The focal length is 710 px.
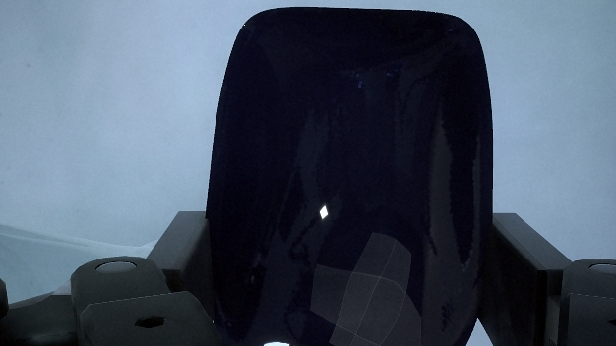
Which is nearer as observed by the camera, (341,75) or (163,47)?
(341,75)

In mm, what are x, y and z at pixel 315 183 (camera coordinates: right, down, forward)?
(1, 2, 141)

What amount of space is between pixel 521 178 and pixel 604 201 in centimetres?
3.0

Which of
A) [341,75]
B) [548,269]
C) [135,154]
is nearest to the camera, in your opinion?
[548,269]

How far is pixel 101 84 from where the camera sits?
0.34 m

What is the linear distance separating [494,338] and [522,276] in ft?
0.07

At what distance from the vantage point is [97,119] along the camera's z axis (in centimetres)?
33.8

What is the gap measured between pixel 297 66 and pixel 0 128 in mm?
282

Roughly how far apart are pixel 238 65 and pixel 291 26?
0.036ft

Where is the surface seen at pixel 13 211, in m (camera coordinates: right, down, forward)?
(-0.145, 0.019, 0.351)

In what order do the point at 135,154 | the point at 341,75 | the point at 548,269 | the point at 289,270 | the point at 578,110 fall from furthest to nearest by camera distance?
the point at 135,154, the point at 578,110, the point at 289,270, the point at 341,75, the point at 548,269

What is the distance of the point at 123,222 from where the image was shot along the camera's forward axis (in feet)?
1.07

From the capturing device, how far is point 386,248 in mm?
147

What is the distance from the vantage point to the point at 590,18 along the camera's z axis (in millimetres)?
259

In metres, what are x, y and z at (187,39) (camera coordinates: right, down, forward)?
(-0.055, -0.061, 0.324)

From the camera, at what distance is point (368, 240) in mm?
147

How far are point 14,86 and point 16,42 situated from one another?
2.3 cm

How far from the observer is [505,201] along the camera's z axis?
262mm

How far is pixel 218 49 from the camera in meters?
0.32

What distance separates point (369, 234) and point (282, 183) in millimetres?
22

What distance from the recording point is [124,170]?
328mm

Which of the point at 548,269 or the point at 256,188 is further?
the point at 256,188
